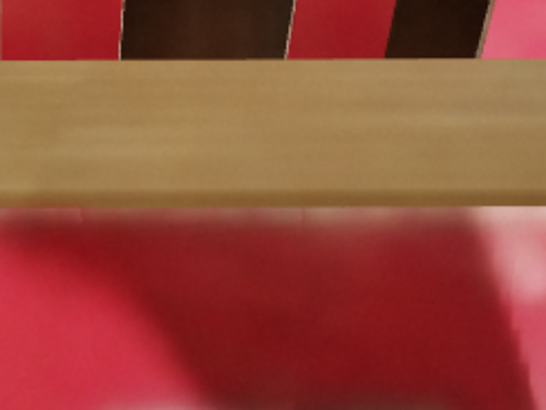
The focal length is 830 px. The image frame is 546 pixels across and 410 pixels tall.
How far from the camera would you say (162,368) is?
0.254 feet

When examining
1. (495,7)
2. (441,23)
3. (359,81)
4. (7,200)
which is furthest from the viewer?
(441,23)

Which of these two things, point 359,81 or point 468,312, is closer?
point 468,312

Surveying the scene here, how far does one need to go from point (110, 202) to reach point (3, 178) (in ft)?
0.04

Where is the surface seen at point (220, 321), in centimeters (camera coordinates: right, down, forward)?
(-0.5, 1.0, 7.5)

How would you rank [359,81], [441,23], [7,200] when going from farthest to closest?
1. [441,23]
2. [359,81]
3. [7,200]

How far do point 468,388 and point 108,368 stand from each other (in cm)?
3.3

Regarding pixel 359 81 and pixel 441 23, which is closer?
pixel 359 81

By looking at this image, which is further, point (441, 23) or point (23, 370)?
point (441, 23)

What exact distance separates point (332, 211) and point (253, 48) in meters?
0.13

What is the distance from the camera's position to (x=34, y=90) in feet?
0.30

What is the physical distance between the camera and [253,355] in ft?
0.25

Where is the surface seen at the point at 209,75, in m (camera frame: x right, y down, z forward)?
(-0.008, -0.015, 0.097)

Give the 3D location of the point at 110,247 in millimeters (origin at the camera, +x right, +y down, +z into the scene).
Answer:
(-14, 4, 71)

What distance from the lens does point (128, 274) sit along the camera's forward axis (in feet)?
0.24

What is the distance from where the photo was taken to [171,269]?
0.07 m

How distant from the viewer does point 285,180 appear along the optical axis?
0.243ft

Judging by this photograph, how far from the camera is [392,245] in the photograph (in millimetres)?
72

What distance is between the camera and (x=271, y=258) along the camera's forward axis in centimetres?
7.2

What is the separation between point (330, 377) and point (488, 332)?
15 mm

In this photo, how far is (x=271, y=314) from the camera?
0.246 ft

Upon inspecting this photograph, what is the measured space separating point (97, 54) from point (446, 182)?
0.10 m
